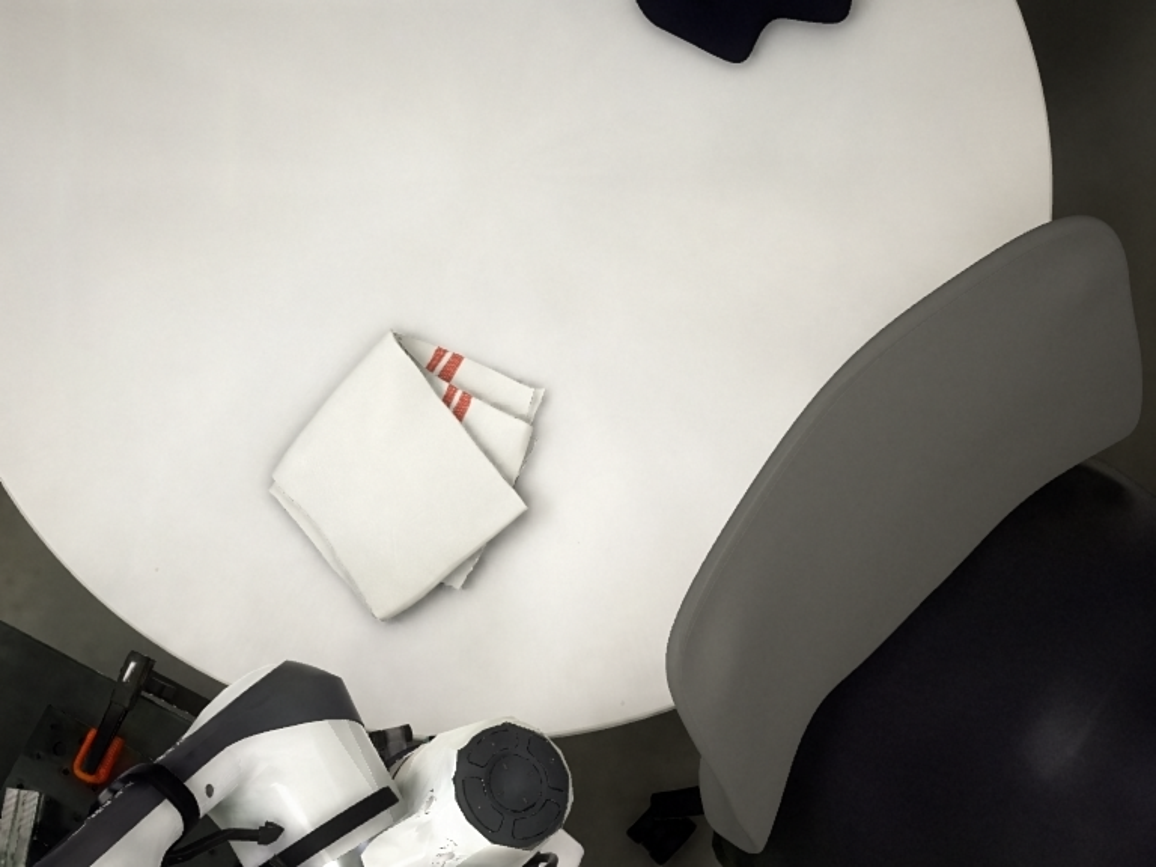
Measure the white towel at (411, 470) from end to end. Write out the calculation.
Physical span ≈ 19.9 cm
Endpoints: (331, 566), (496, 371)
Span in pixels = √((496 - 331)² + (566 - 371)²) = 255 px
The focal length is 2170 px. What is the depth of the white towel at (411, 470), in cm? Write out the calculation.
Distance = focal length · physical span / span in pixels = 2170 · 19.9 / 255 = 169.3 cm
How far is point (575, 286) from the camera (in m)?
1.727
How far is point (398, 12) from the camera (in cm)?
178.5
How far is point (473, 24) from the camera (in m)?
1.780
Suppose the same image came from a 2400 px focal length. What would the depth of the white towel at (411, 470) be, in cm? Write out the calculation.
Distance = focal length · physical span / span in pixels = 2400 · 19.9 / 255 = 187.3 cm
